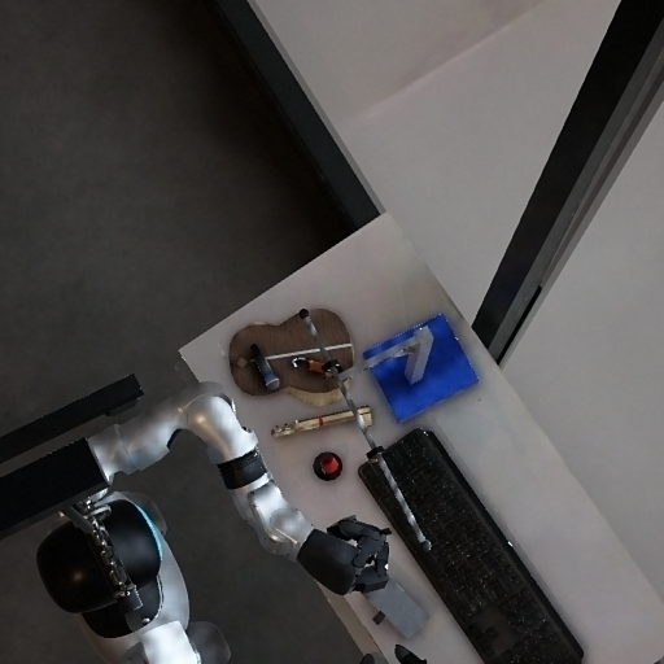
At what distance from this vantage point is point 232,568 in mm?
3139

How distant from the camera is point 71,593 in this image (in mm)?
1852

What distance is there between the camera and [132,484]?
3177 millimetres

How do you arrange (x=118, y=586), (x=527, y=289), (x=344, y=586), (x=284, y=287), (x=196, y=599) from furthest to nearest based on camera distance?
(x=196, y=599)
(x=284, y=287)
(x=527, y=289)
(x=344, y=586)
(x=118, y=586)

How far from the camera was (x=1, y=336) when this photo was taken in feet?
10.649

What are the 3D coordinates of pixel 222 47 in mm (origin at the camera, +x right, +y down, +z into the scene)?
(-232, -602, 3397)

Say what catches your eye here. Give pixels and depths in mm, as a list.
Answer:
- microphone (274,381): 2447 mm
- case (383,601): 2361 mm
- mic stand (326,464): 2394 mm
- guitar back plate (274,348): 2480 mm

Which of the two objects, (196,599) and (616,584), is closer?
(616,584)

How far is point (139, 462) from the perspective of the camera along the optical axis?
2074 millimetres

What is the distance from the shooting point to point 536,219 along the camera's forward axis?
2.055m

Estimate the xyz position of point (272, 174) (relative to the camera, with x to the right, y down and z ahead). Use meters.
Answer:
(-0.122, -0.327, 3.331)

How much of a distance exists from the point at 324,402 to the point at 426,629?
1.228 ft

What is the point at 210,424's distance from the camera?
6.788 feet

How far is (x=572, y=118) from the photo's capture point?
1758mm

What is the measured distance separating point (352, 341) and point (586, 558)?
485 mm

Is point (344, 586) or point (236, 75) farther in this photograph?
point (236, 75)

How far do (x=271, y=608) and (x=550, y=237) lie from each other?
1.304 meters

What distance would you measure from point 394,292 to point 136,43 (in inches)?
45.75
